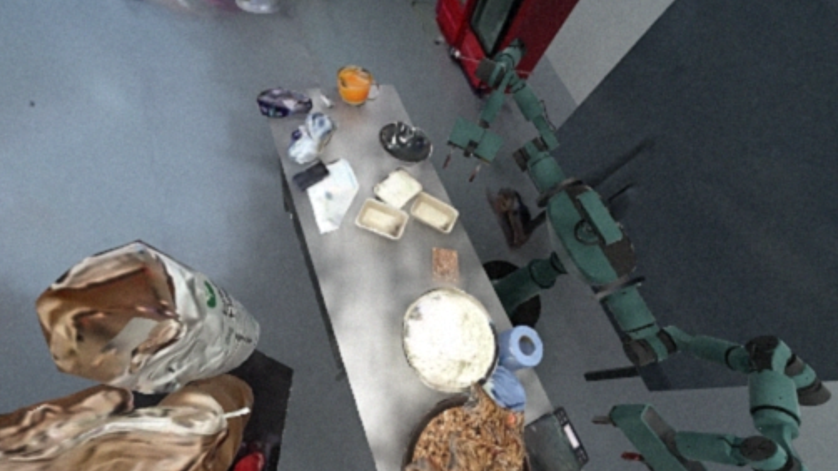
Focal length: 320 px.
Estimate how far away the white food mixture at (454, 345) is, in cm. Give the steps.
True size ≈ 29.2 cm
Edge pixels: (407, 322), (492, 364)
Size in the image = √((492 − 407)² + (364 − 322)²) = 95 px
Depth = focal length × true size ÷ size in the image = 320 × 29.2 ÷ 95 = 98.4 cm
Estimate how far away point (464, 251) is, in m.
1.297
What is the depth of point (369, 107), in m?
1.494
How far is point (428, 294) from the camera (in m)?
1.046
